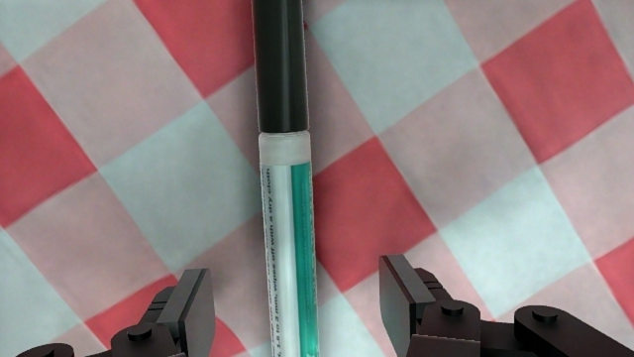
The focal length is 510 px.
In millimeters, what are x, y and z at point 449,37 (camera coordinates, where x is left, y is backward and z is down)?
(-43, -165, -46)

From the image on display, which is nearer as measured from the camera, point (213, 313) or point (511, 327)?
point (511, 327)

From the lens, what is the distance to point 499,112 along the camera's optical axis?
0.171 m

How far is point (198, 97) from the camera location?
16.3 centimetres

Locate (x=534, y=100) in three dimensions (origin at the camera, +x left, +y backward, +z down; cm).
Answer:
(-7.2, -16.8, -2.6)

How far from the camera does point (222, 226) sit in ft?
0.554

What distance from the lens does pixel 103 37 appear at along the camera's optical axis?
15.8cm

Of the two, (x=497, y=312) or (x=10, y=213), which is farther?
(x=497, y=312)

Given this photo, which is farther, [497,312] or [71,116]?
[497,312]

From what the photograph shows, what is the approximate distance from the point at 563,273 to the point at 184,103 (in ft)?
0.478

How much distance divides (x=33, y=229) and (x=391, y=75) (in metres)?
0.128

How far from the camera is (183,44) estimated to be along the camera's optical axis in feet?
0.515

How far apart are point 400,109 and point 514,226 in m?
0.059

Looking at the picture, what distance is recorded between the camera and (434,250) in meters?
0.179

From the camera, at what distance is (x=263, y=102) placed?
0.496 ft

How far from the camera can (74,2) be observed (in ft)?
0.509
